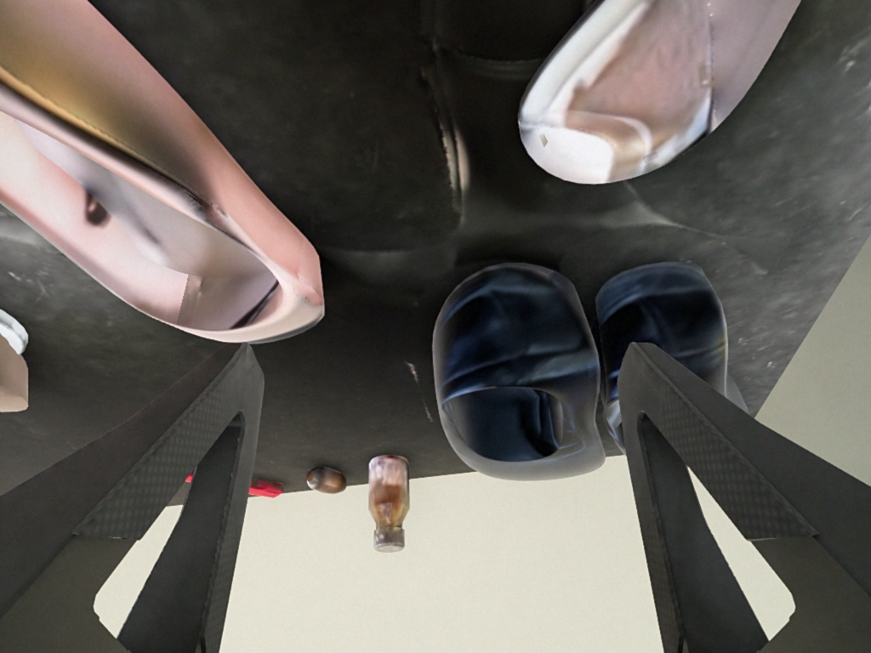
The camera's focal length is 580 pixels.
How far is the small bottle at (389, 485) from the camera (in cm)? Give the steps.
Actual size ≈ 6.2 cm
Edges: (389, 455), (389, 526)
Apparent size = 526 - 455 = 71 px
Depth = focal length * actual size / apparent size = 580 * 6.2 / 71 = 50.6 cm
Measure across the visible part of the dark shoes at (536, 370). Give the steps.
Actual size ≈ 8.7 cm
Edges: (434, 378), (599, 366)
Apparent size = sqrt((599 - 434)^2 + (378 - 366)^2) = 165 px
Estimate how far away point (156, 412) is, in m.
0.091
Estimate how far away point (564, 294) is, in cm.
29.7
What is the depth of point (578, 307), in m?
0.304
